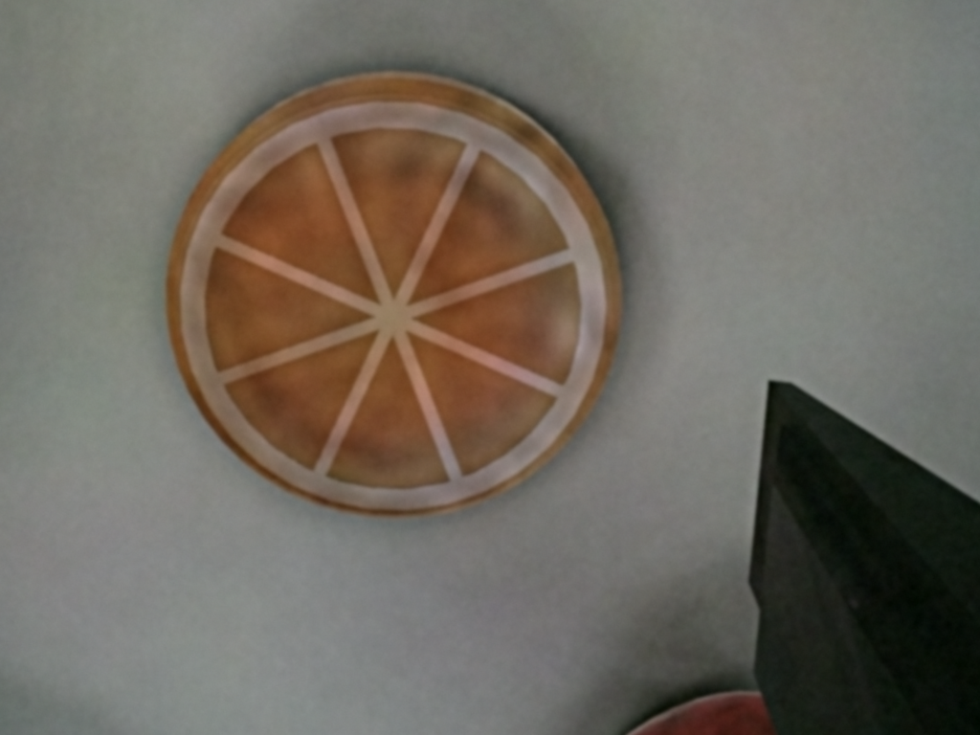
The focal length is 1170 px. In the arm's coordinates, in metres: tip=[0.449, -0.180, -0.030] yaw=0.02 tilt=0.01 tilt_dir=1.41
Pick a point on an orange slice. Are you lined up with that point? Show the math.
Orange slice: at (325, 250)
Spot straight below the gripper: (346, 342)
Offset right in the image ≈ -0.002 m
Offset up in the image ≈ 0.012 m
Image right, in the arm's axes = (cos(yaw), sin(yaw)) = (cos(0.02), sin(0.02)) = (1.000, 0.020)
Image up, in the arm's axes = (-sin(yaw), cos(yaw)) = (-0.020, 1.000)
Move = offset right * image right + offset up * image up = -0.002 * (1.000, 0.020) + 0.012 * (-0.020, 1.000) = (-0.002, 0.012) m
Goal = tip + move = (0.449, -0.180) + (-0.002, 0.012) = (0.447, -0.168) m
Length of the move = sqrt((-0.002)^2 + 0.012^2) = 0.012 m
Lined up (within 0.02 m)? 0.012 < 0.02, so yes
